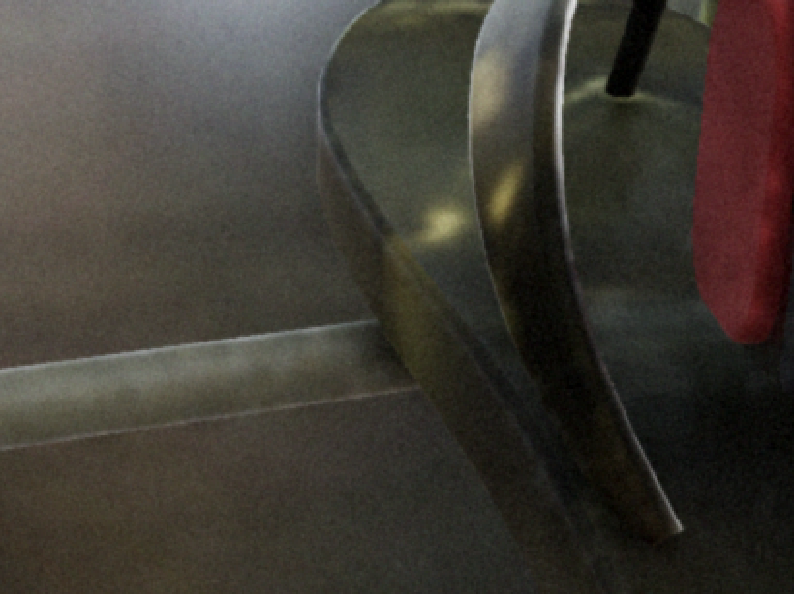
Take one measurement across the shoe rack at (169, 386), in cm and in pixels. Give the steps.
Real size ≈ 1.2 cm
Opposite edges: (25, 365), (37, 444)
Size in pixels = √((37 − 25)² + (444 − 365)²) = 80 px
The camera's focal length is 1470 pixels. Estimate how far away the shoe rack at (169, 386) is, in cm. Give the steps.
Distance from the camera = focal length × real size ÷ size in pixels = 1470 × 1.2 ÷ 80 = 22.1 cm
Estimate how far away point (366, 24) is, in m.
0.297
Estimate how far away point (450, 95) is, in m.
0.271
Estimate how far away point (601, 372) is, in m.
0.152
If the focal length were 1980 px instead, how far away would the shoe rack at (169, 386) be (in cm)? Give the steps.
Distance from the camera = focal length × real size ÷ size in pixels = 1980 × 1.2 ÷ 80 = 29.7 cm
